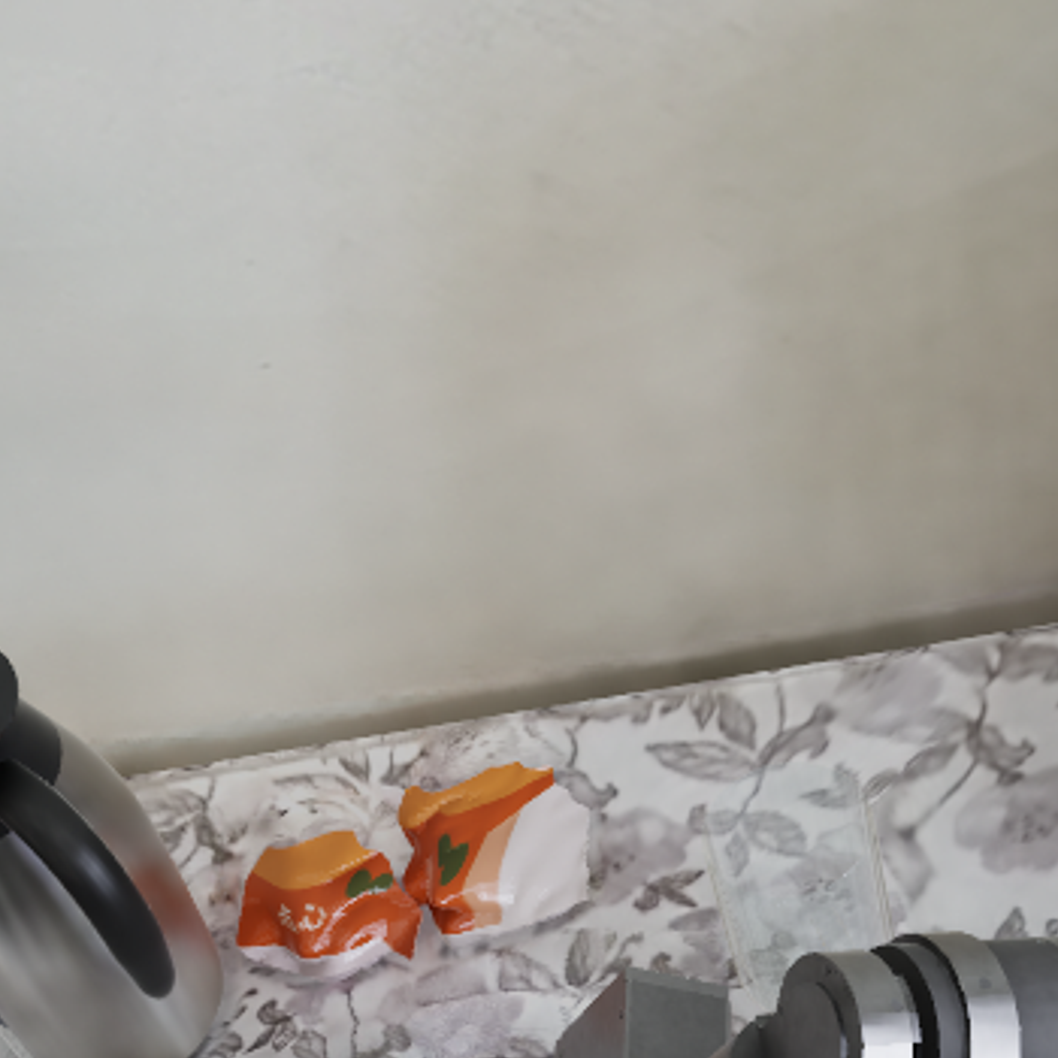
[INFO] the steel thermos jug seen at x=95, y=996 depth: 1.23 metres.
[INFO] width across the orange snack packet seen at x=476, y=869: 0.10 metres.
